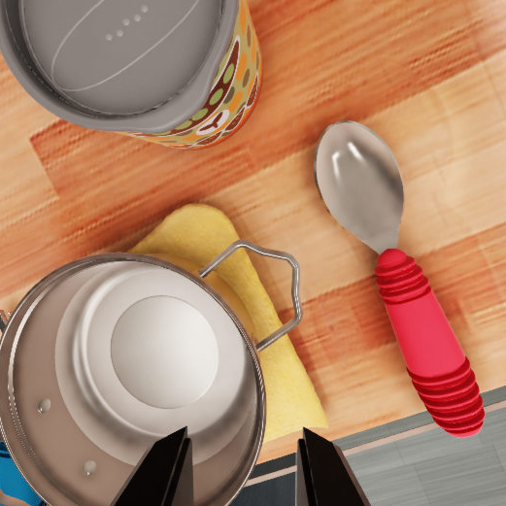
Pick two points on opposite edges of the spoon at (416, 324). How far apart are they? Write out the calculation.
Actual size ≈ 13.7 cm
Endpoints: (335, 122), (462, 437)
Size in the image = √((462 − 335)² + (437 − 122)²) = 340 px
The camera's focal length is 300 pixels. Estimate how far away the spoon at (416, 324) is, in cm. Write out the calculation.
Distance = focal length × actual size / size in the image = 300 × 13.7 / 340 = 12.1 cm
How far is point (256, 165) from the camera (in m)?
0.136
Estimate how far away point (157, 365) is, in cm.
13.8
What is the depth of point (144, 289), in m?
0.137
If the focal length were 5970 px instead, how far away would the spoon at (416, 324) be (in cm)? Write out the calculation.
Distance = focal length × actual size / size in the image = 5970 × 13.7 / 340 = 240.6 cm
